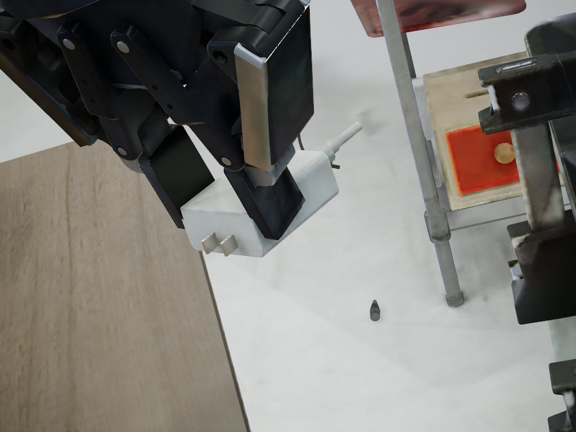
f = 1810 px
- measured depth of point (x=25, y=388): 0.77 metres
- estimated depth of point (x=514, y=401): 1.96 metres
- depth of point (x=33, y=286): 0.85 metres
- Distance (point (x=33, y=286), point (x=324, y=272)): 1.48 metres
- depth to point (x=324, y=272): 2.33 metres
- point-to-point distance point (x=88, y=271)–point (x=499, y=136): 1.26 metres
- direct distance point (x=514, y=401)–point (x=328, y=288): 0.40 metres
